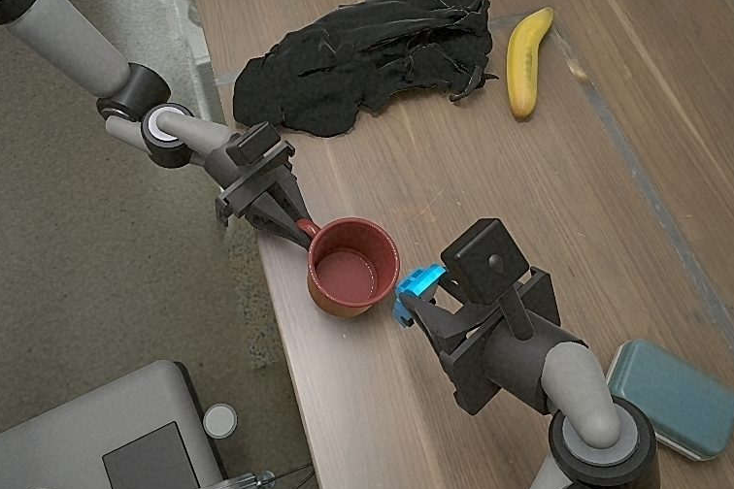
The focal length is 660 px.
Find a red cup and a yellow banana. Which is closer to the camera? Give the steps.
Red cup: at (355, 266), depth ≈ 73.6 cm
Yellow banana: at (542, 20), depth ≈ 87.3 cm
Comparison: 73.6 < 87.3
Closer to the camera: red cup
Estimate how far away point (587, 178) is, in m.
0.805
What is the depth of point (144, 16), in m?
2.036
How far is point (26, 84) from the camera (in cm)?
191.3
